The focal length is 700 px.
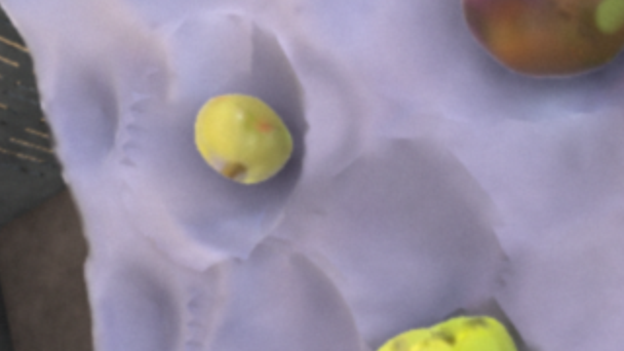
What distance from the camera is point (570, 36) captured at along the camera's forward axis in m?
0.165

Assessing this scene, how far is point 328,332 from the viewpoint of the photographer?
0.233m

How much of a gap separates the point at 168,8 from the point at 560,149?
142 millimetres

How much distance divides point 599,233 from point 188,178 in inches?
5.80

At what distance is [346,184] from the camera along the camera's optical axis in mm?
212

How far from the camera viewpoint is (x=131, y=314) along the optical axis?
25.2cm

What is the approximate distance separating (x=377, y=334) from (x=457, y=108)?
0.068 metres

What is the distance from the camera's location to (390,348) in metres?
0.177

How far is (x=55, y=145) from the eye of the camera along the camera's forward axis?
0.277 meters

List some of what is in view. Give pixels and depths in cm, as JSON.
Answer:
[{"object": "yellow pepper", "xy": [254, 149], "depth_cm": 23.5}]

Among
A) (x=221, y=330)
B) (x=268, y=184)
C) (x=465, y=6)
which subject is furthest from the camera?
(x=268, y=184)

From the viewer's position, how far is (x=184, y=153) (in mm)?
262

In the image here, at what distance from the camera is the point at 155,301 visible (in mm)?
255

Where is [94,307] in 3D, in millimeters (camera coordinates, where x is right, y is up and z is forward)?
(-74, -46, 251)

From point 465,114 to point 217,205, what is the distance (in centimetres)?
10.3

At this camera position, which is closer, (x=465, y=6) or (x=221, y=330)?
(x=465, y=6)

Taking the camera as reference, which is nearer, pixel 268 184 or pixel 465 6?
pixel 465 6

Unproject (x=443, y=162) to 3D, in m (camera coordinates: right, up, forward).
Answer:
(0.038, 0.004, 0.196)
